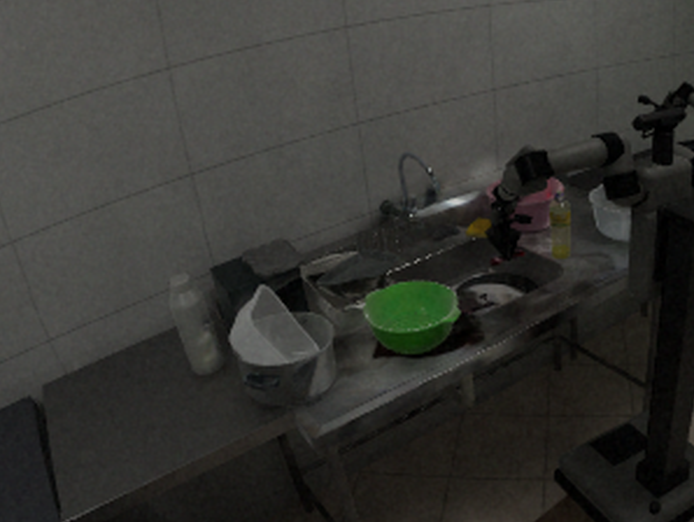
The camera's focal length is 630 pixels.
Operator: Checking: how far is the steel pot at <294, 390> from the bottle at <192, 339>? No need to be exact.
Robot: My estimate is 34cm.
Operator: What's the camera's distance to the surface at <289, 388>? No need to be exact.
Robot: It's roughly 149cm from the lens.
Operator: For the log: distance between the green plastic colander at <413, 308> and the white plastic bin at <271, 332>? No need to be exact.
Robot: roughly 39cm
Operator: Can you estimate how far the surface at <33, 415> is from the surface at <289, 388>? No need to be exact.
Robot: Roughly 84cm.
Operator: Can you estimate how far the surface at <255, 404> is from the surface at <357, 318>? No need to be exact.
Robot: About 40cm, straight-line.
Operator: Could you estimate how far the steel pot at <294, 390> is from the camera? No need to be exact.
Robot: 149cm or so.
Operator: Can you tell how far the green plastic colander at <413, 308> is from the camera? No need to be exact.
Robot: I'd estimate 173cm.
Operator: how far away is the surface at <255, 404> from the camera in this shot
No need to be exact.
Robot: 154cm or so.
